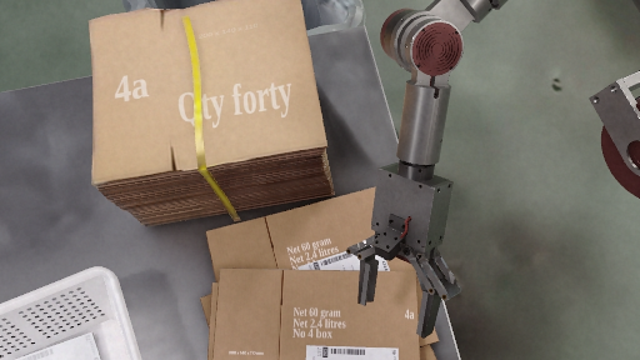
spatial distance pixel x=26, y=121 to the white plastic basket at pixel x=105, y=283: 39.3cm
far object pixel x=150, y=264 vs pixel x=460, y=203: pixel x=460, y=203
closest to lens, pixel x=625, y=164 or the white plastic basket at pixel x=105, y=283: pixel x=625, y=164
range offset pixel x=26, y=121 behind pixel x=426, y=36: 44.0cm
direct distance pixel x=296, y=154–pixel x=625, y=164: 39.3cm
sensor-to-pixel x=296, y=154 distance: 82.7cm
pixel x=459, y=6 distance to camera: 72.5cm
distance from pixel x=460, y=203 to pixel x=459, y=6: 118.4cm
